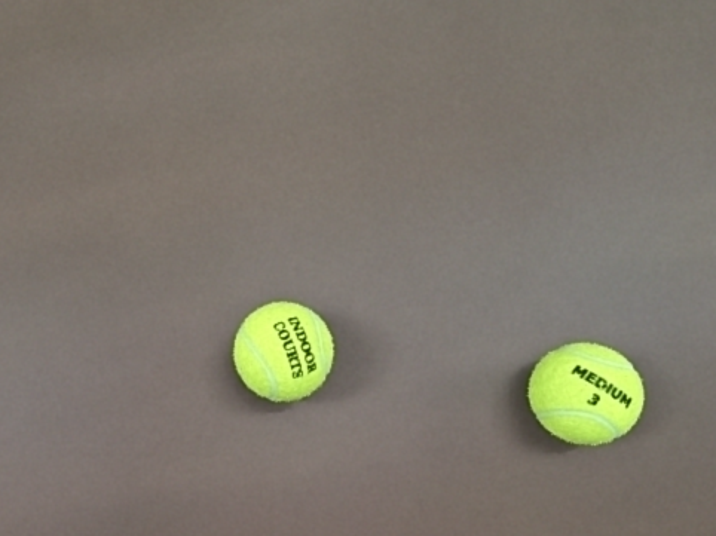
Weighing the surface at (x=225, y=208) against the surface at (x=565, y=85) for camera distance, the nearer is the surface at (x=225, y=208).
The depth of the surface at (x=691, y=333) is 46.9 cm.
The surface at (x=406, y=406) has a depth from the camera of 42.0 cm.
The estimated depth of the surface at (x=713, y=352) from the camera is 46.8 cm.
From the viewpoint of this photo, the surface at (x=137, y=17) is 47.9 cm away.
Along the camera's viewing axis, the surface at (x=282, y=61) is 48.7 cm out.
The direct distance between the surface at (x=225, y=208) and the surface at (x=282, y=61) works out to 13.7 cm.
